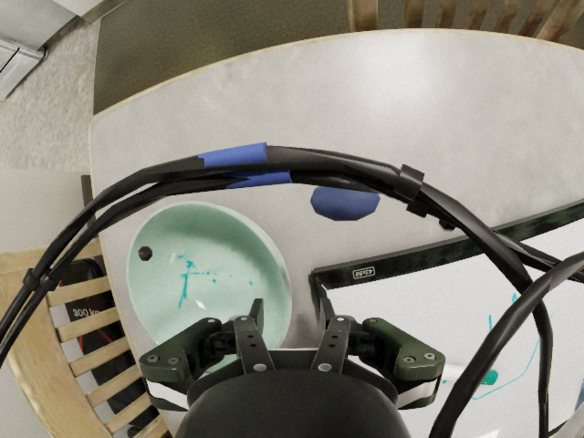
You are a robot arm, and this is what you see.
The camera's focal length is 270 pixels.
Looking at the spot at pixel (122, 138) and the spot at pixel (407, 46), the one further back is the spot at pixel (122, 138).
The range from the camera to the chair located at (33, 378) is 22.1 centimetres.
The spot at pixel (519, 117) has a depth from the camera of 21.1 centimetres.
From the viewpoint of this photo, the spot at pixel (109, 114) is 28.1 centimetres away.
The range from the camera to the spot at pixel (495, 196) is 22.6 centimetres.
